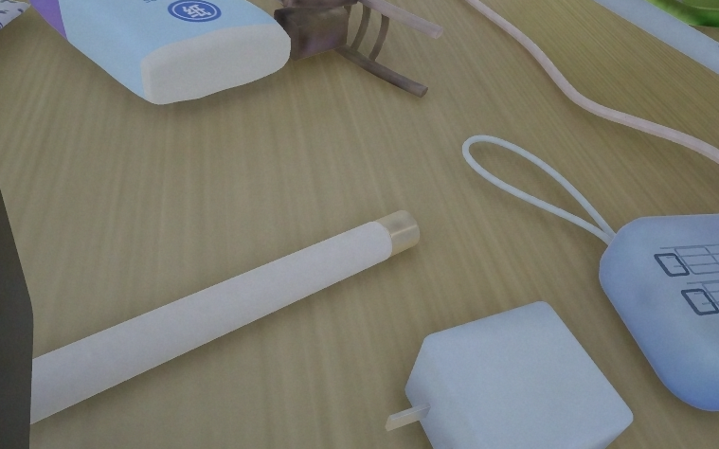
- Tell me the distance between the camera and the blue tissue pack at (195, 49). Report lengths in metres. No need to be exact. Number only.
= 0.22
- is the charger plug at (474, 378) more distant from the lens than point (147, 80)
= no
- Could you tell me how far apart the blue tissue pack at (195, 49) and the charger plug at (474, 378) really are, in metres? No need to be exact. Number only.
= 0.16
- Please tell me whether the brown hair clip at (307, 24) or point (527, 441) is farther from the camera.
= brown hair clip at (307, 24)
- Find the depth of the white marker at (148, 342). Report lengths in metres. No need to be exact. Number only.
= 0.14
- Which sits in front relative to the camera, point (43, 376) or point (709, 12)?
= point (43, 376)
